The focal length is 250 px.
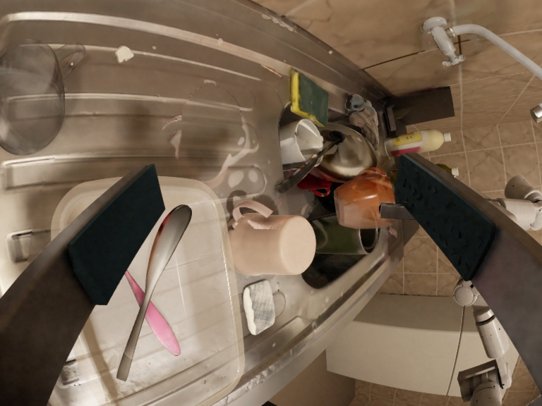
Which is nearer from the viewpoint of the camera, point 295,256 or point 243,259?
point 295,256

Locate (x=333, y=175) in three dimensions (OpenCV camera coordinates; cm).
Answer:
(13.1, -5.7, 51.9)

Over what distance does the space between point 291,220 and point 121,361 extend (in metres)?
0.24

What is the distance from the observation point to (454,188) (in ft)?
0.20

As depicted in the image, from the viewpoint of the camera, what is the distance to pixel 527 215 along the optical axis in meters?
0.26

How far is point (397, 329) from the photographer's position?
5.140ft

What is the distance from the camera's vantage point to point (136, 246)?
0.07 meters

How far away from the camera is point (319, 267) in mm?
599

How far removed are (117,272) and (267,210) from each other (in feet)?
0.71

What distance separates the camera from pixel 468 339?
118.8 centimetres

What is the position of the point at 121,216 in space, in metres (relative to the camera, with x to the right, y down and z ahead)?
(-0.044, 0.004, 0.066)

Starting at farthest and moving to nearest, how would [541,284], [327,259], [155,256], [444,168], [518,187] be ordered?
[444,168]
[327,259]
[518,187]
[155,256]
[541,284]

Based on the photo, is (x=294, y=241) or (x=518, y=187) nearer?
(x=294, y=241)

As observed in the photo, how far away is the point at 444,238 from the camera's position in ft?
0.20

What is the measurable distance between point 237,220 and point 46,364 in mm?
276

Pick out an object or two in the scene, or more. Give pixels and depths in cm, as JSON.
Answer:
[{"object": "pink utensil", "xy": [174, 347], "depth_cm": 23.3}, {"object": "cream bottle", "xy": [418, 142], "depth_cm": 75.7}, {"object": "beige-pink cup", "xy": [293, 254], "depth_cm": 26.4}, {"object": "blue-grey sponge", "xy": [254, 298], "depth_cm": 32.7}, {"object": "amber glass cup", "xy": [366, 185], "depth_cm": 34.3}, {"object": "clear mug", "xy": [36, 120], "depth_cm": 12.0}]

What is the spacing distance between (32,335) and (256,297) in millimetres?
319

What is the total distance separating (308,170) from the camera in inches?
17.13
